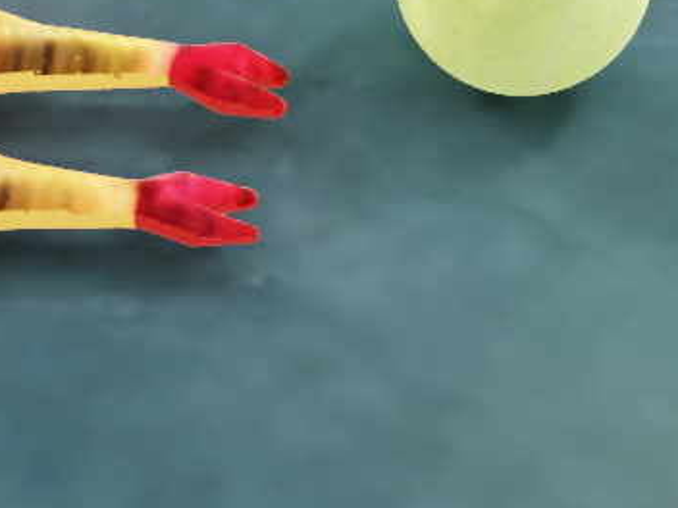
Relative to the camera, the spot at pixel (590, 31) sits at a depth of 50.5 centimeters.
A straight line from the spot at pixel (147, 56) to the spot at pixel (607, 16) would be 11.5 centimeters long.
The distance from the camera to the spot at pixel (18, 56) is 50.9 centimeters.
Looking through the camera, the spot at pixel (199, 235) is about 47.6 centimeters away.
distance from the spot at pixel (62, 204) to the spot at pixel (476, 4) is roughly 11.2 centimeters
Along the camera's viewing axis, the spot at pixel (147, 56) is 51.5 centimeters out.
The distance of the spot at pixel (18, 56) from the spot at pixel (590, 31) is about 14.2 centimeters.
From the lens, the spot at pixel (607, 16) is about 50.6 centimeters away.
